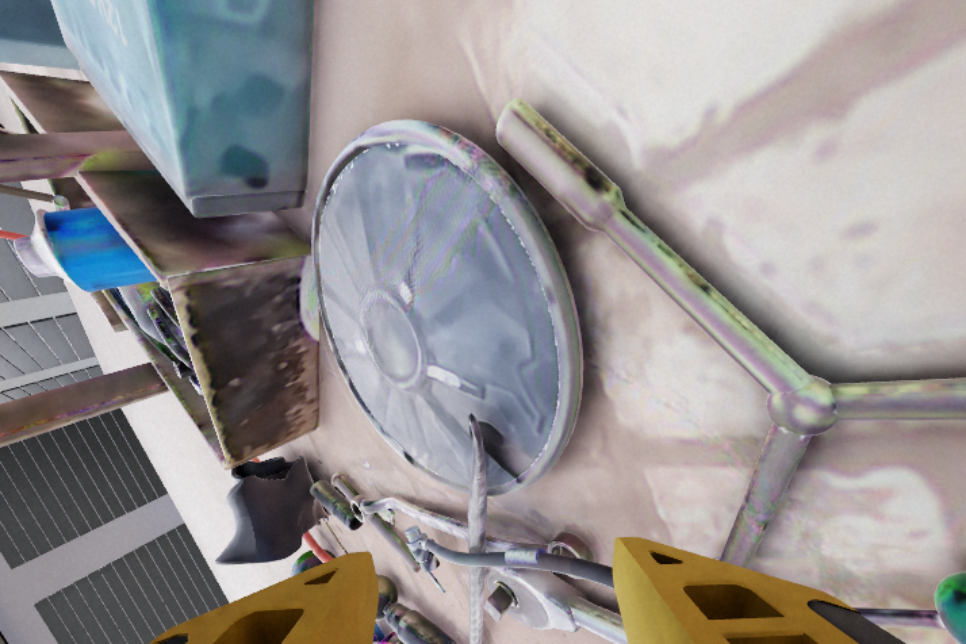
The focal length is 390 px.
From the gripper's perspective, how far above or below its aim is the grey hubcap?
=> 2.6 cm up
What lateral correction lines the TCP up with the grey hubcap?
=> 1.6 cm left
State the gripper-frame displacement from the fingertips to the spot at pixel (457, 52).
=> 1.2 cm left, 13.4 cm up and 13.0 cm forward
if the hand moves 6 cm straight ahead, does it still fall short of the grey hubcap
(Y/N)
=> Y
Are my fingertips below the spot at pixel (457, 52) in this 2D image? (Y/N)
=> Y
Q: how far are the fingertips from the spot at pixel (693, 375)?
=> 10.3 cm
